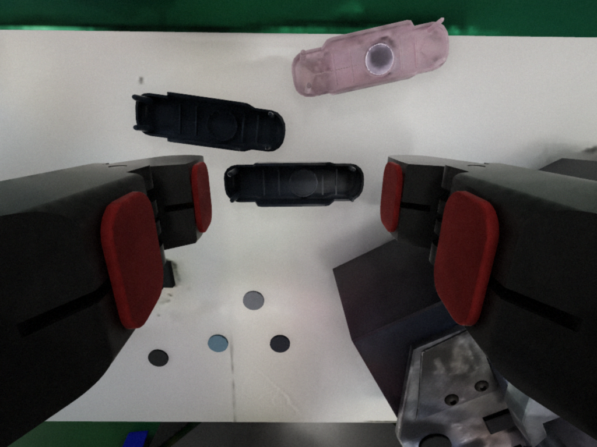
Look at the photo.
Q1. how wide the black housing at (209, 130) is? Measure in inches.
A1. Around 1.1 inches

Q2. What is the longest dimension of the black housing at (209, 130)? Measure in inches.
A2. Around 3.6 inches

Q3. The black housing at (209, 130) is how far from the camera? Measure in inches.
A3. Around 6.9 inches

